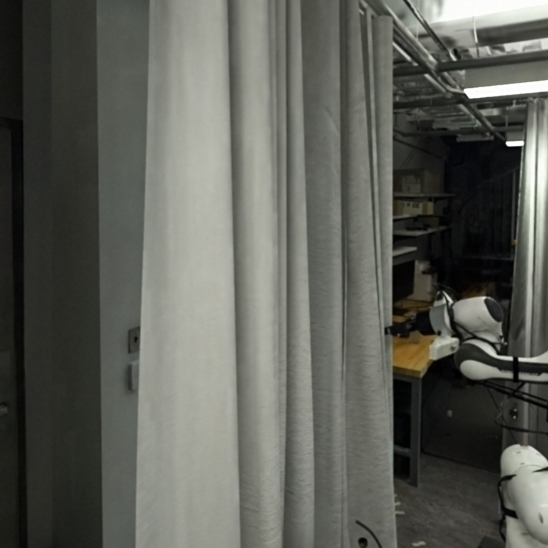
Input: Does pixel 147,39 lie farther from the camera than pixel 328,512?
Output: Yes
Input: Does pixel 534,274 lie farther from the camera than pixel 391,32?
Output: Yes
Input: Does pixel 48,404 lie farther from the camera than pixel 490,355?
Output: Yes
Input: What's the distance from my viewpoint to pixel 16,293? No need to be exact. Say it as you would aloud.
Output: Two hundred ten centimetres
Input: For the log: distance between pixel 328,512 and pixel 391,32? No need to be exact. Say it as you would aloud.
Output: One hundred forty-one centimetres
